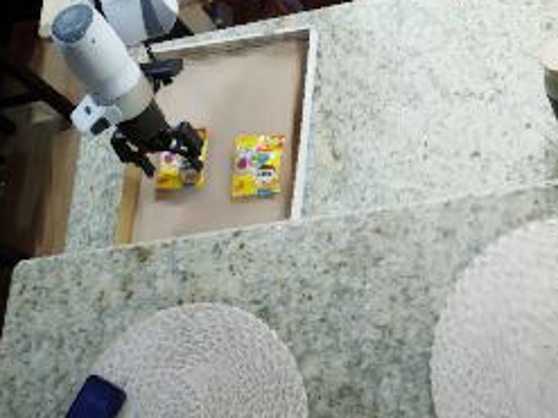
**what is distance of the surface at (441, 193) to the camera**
Roughly 1.50 meters.

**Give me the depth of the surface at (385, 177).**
Roughly 1.55 meters.

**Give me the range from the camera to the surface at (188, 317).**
Roughly 1.46 meters.

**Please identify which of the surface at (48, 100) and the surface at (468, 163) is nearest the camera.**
The surface at (468, 163).

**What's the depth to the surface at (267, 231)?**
Roughly 1.47 meters.

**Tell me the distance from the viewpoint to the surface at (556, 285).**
Roughly 1.24 meters.

